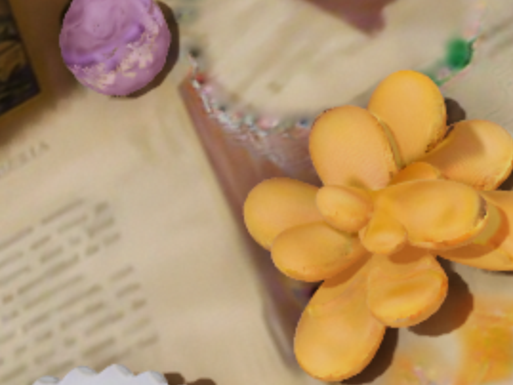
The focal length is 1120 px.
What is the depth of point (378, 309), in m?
0.19
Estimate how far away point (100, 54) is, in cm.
24.4
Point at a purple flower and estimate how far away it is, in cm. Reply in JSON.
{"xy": [109, 33], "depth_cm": 24.7}
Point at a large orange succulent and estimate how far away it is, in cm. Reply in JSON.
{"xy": [424, 176], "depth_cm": 20.0}
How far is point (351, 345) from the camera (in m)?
0.20
